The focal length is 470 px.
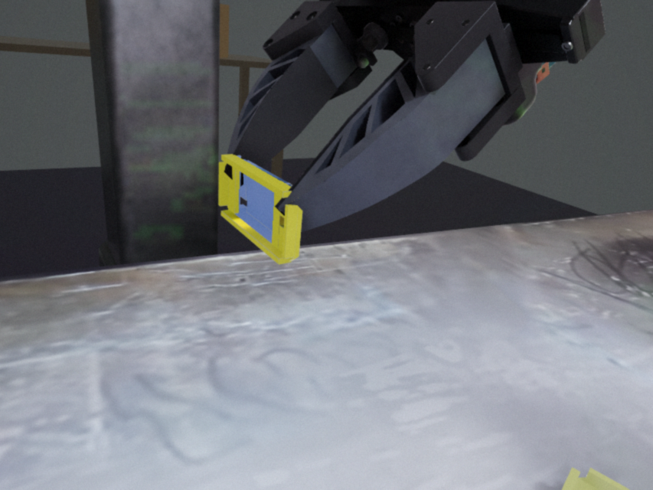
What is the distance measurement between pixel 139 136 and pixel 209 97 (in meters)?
0.072

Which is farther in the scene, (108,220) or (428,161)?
(108,220)

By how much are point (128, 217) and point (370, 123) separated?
34.3 cm

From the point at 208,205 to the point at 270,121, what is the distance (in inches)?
10.88

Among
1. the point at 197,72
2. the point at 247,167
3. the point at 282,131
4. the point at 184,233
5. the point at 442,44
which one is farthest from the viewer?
the point at 184,233

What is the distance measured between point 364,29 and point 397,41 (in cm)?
1.6

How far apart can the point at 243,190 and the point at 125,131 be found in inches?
9.67

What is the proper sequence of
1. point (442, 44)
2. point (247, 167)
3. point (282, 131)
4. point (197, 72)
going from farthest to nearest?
1. point (197, 72)
2. point (282, 131)
3. point (247, 167)
4. point (442, 44)

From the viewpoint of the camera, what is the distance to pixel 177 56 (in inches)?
15.76

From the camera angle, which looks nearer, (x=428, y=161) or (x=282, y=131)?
(x=428, y=161)

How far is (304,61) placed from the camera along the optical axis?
0.690 ft

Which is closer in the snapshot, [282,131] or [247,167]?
[247,167]

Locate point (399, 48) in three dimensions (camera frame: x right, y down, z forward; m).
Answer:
(0.033, -0.089, 0.212)

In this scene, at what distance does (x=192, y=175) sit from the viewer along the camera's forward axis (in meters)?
0.448

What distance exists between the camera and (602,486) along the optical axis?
13.5 centimetres

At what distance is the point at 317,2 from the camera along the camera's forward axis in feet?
0.707

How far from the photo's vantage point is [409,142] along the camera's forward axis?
0.497 feet

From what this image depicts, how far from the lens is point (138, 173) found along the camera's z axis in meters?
0.420

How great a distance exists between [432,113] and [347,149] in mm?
29

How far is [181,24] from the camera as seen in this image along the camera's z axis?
39.3 centimetres

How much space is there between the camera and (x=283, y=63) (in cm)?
21.6

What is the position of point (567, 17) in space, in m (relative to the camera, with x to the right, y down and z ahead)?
(0.070, -0.066, 0.137)

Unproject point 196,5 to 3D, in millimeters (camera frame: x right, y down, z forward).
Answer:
(-110, -203, 393)
